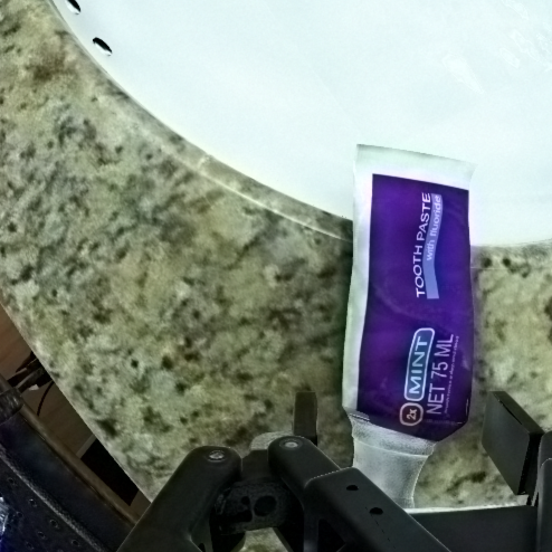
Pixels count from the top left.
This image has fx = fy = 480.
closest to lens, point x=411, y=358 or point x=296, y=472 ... point x=296, y=472
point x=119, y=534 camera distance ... 14 in
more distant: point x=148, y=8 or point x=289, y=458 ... point x=148, y=8
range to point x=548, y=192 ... 9 in
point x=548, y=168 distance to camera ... 10 in
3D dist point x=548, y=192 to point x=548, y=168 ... 1 in
